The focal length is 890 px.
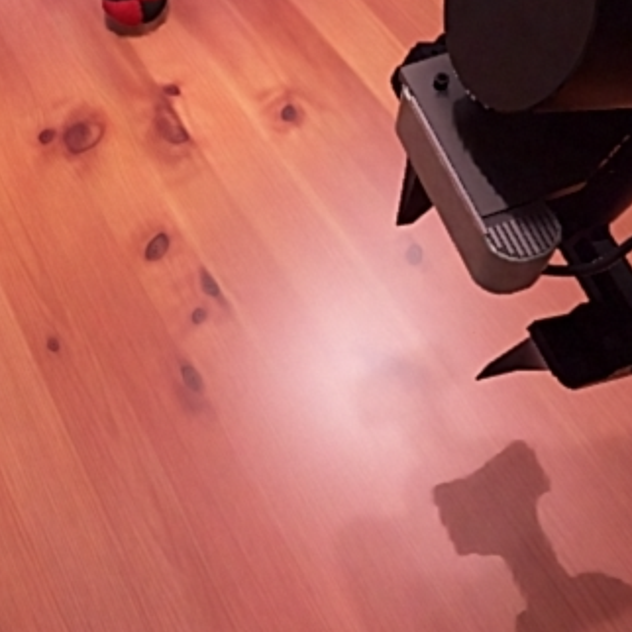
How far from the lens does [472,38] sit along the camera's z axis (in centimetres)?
27.0

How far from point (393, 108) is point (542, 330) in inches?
16.21

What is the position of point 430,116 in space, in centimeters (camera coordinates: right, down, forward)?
(3.7, -6.5, 29.4)

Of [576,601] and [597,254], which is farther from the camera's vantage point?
[576,601]

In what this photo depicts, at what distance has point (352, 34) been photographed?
0.76 meters

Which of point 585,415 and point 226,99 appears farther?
point 226,99

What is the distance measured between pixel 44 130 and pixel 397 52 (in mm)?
306

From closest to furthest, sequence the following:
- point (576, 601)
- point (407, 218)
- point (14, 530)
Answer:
point (407, 218), point (576, 601), point (14, 530)

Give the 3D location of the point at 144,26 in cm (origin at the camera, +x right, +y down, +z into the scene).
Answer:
(-15.4, -26.1, 78.7)

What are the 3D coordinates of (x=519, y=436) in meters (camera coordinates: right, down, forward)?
(0.130, 0.078, 0.592)

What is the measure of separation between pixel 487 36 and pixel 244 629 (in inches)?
16.11

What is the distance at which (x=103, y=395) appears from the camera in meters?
0.63

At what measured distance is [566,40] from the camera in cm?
23.9

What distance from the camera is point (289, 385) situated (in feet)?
2.04

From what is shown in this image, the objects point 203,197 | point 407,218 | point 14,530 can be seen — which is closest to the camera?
point 407,218

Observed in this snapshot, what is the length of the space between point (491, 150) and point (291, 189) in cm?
41.5

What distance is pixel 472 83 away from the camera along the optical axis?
0.894 feet

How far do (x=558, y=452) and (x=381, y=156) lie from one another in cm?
26.1

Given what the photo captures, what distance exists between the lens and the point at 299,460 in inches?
23.52

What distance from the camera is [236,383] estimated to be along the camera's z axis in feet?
2.05

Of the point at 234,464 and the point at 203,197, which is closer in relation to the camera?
the point at 234,464

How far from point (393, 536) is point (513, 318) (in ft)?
0.56

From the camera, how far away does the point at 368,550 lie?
22.36 inches
